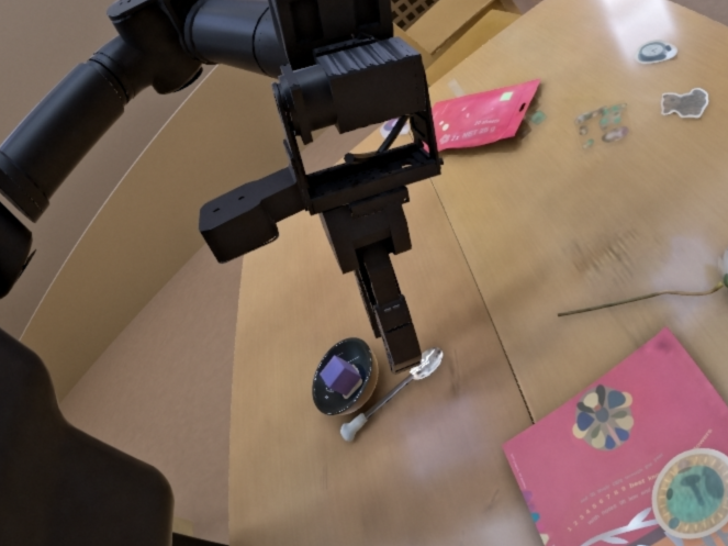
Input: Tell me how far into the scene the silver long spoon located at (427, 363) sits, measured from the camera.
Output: Approximately 18.9 in
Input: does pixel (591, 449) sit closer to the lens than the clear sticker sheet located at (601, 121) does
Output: Yes
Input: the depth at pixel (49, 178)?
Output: Approximately 16.1 in
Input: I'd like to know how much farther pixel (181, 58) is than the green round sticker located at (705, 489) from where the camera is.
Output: Approximately 9.3 in
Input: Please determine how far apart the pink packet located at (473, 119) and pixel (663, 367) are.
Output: Approximately 17.6 in
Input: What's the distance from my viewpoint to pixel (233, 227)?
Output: Approximately 11.6 in
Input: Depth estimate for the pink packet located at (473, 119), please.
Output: Approximately 24.6 in
